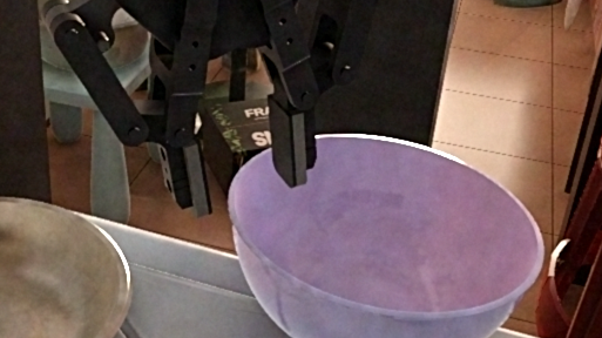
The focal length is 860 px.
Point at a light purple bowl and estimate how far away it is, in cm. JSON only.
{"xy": [318, 261], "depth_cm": 47.1}
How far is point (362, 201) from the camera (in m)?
0.48
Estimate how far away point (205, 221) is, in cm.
181.8
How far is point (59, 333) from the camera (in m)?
0.42
